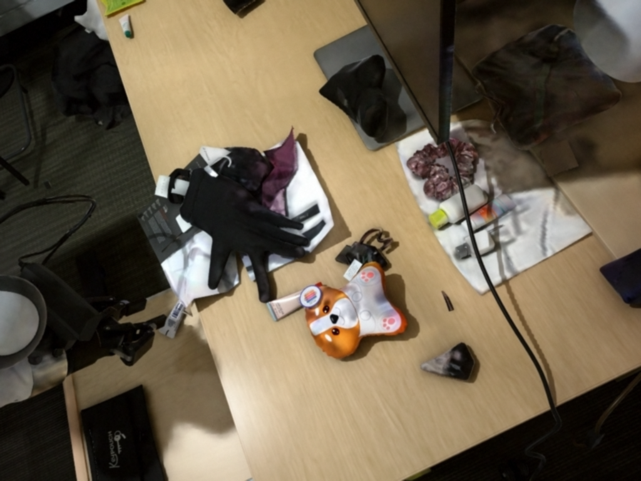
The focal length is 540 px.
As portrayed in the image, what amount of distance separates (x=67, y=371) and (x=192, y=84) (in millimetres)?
568

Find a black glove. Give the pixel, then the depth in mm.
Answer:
(219,212), 836 mm

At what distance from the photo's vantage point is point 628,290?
0.675m

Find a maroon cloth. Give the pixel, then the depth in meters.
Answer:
(283,175), 0.868 meters

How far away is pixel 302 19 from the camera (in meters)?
1.031

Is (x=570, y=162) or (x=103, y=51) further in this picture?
(x=103, y=51)

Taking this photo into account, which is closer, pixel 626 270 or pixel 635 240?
pixel 626 270

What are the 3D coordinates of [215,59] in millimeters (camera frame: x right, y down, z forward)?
(-203, -348, 1035)

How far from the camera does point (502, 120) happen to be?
832 mm

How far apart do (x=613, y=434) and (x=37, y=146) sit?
2153 mm

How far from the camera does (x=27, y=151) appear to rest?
2094mm

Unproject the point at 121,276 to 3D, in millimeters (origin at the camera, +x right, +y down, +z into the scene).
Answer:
(-661, 119, 1778)

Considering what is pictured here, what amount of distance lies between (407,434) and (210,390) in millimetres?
324

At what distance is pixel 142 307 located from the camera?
871 millimetres

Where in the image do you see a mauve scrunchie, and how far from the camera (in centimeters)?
(435, 175), 81.8 centimeters

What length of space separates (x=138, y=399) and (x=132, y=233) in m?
1.081

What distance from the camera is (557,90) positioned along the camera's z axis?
822 millimetres

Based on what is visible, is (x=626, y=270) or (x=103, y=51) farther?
(x=103, y=51)

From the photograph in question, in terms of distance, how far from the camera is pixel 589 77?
826 millimetres

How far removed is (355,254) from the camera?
0.795 metres
